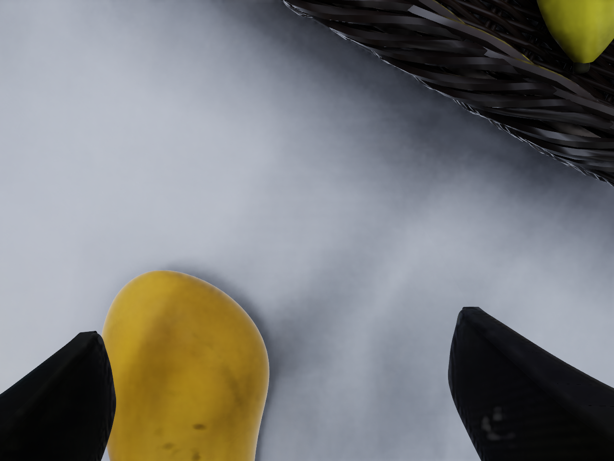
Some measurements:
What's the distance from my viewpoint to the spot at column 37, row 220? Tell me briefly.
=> Roughly 20.4 centimetres.
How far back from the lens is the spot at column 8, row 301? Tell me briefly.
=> Approximately 20.9 centimetres.
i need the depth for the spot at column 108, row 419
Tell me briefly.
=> Around 11.2 centimetres.
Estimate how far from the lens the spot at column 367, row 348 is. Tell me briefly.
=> 22.7 centimetres.
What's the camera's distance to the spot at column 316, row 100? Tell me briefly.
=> Around 20.6 centimetres.
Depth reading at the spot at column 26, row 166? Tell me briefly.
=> Approximately 20.0 centimetres.
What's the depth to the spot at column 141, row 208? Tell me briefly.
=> 20.7 centimetres from the camera.
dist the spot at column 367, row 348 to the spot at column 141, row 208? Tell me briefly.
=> roughly 11.6 centimetres
